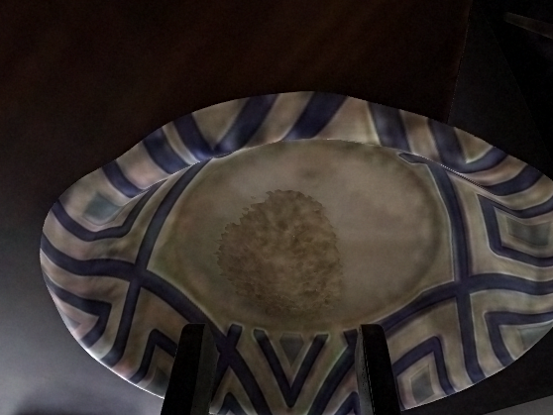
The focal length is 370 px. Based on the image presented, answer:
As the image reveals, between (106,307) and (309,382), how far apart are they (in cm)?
9.1

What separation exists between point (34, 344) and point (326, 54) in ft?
0.649

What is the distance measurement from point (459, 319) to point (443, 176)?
0.062 meters

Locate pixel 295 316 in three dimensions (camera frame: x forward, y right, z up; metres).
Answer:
(0.168, 0.009, -0.049)

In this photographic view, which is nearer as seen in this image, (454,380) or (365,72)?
(365,72)

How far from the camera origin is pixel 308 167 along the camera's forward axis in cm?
11.7

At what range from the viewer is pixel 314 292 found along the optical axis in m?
0.154

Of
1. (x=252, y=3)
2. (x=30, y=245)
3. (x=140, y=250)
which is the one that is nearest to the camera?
(x=252, y=3)

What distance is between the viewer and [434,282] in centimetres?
14.1

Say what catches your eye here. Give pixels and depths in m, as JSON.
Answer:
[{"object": "pale grains", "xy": [290, 227], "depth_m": 0.129}]

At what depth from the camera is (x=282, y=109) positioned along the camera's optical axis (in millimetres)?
68

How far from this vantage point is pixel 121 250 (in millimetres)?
113

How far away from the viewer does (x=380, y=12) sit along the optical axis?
0.089 m

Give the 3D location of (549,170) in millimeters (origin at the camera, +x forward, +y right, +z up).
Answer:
(950, 724, 97)

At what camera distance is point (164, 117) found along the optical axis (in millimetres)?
109

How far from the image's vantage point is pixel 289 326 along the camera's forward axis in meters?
0.168

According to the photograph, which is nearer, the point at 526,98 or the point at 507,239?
the point at 507,239

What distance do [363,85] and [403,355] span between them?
0.363 feet
